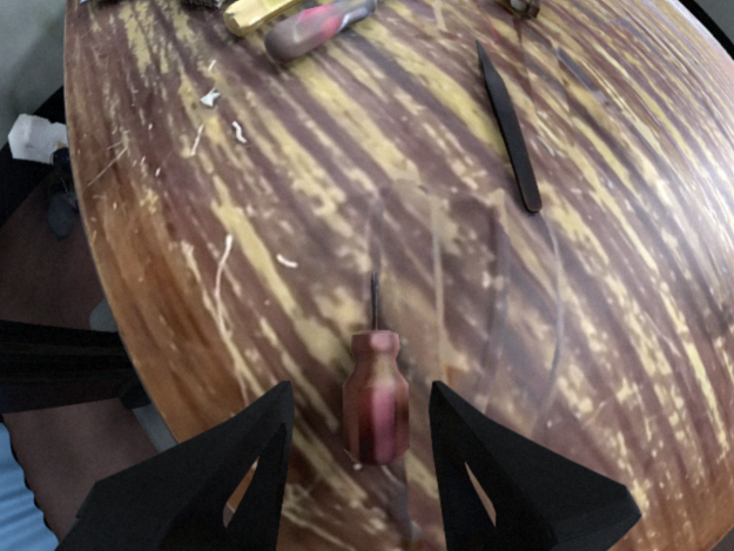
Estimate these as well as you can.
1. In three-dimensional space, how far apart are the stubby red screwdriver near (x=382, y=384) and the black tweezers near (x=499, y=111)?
around 13.8 centimetres
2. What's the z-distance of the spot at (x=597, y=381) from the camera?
around 12.6 centimetres
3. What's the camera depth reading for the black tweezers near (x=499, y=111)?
around 14.6 centimetres
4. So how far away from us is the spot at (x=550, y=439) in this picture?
around 12.2 centimetres
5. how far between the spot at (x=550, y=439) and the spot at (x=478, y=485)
around 3.7 centimetres
